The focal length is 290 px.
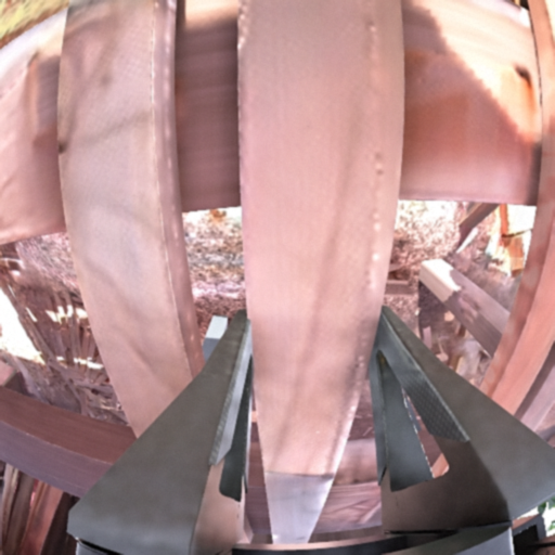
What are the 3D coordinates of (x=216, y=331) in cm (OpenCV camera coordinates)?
(-16.0, 14.0, 73.2)

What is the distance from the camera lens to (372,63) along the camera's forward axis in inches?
2.33

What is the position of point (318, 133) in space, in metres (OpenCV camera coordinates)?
(0.010, -0.037, 0.067)

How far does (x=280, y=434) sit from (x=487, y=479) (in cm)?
9.2

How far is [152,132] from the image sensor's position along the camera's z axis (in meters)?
0.071

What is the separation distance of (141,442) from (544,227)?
0.156 metres

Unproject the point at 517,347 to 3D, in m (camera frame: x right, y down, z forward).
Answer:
(0.118, 0.034, 0.104)

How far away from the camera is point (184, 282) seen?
0.321 feet

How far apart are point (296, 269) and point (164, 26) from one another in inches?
3.50

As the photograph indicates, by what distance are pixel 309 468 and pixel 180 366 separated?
0.084m

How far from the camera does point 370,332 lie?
0.090 meters

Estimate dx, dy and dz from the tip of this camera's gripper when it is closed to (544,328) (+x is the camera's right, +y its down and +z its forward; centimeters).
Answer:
(12.4, 1.2, 0.2)

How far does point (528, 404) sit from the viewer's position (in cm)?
13.1

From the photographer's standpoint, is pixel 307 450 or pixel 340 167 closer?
pixel 340 167

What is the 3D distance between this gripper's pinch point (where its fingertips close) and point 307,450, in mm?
67

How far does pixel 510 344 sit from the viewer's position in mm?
109

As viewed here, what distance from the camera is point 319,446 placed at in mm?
114

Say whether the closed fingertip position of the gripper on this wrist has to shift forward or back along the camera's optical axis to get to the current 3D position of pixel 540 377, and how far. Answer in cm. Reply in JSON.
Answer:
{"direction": "forward", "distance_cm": 2.5}

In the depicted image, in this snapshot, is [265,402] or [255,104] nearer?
[255,104]

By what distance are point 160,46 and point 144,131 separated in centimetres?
2.9

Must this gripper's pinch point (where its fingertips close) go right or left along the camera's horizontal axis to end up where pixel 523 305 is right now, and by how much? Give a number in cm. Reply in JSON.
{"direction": "right", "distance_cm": 10.4}

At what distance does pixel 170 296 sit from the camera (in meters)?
0.091

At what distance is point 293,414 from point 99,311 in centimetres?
8.5

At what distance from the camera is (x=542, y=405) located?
132mm

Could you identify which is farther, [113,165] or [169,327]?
[169,327]
